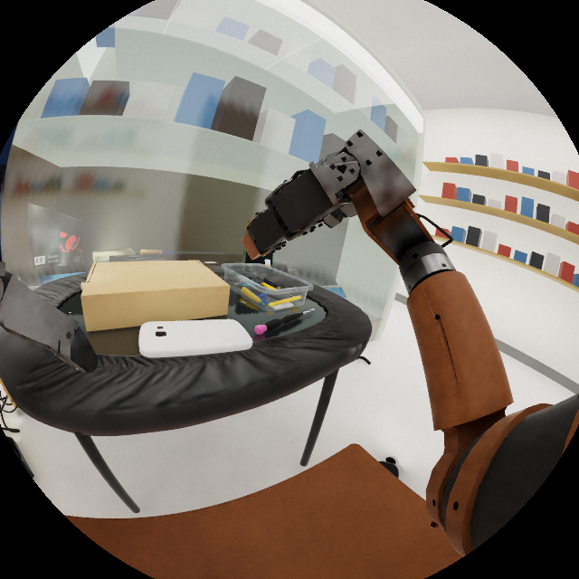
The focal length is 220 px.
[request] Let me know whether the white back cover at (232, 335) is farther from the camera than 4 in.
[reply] Yes.
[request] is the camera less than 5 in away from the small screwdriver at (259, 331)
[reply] No.
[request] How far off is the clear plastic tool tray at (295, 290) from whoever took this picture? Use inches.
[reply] Approximately 14.0 in.
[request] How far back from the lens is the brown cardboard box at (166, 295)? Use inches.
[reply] Approximately 9.2 in.
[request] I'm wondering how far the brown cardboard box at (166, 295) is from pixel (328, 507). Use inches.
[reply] Approximately 11.8 in.
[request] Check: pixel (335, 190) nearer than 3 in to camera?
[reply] No.
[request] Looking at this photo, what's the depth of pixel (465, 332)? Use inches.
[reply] Approximately 3.5 in.
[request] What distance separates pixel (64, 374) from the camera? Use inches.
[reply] Approximately 4.1 in.
